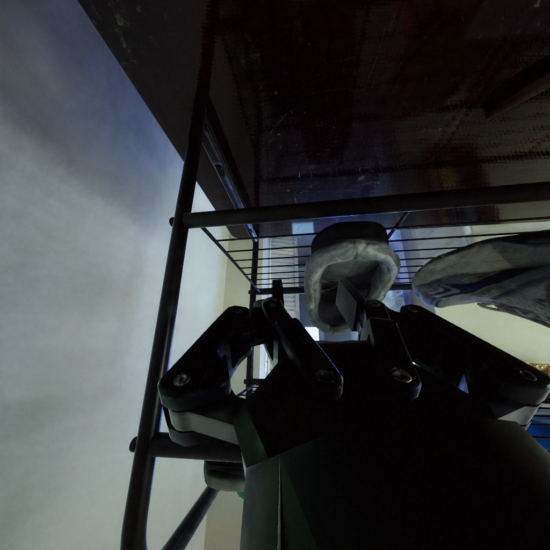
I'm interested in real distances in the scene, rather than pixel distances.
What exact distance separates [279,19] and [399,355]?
0.261m

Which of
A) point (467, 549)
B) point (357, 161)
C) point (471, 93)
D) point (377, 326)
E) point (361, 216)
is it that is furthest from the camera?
point (361, 216)

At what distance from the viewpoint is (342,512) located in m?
0.033

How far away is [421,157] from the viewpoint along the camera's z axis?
12.32 inches

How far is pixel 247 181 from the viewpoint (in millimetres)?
361

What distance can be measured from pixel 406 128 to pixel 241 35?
207 mm

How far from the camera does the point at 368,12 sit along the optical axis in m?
0.178

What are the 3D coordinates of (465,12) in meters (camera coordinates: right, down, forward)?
(0.152, -0.209, 0.178)

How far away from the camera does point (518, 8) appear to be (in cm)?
17.5

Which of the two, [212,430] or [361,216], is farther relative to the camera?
[361,216]

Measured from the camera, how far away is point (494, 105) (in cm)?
24.0

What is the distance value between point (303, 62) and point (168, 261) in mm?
222

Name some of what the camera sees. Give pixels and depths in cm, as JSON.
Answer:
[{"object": "black shoe rack", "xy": [142, 465], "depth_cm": 14.4}, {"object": "grey blue sneaker", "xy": [490, 271], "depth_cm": 22.0}]

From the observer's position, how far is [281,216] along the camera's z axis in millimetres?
188

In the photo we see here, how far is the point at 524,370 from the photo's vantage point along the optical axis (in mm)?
82

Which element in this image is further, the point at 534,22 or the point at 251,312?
the point at 534,22

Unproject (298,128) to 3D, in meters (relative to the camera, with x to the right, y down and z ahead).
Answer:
(0.029, -0.179, 0.272)

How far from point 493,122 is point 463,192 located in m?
0.192
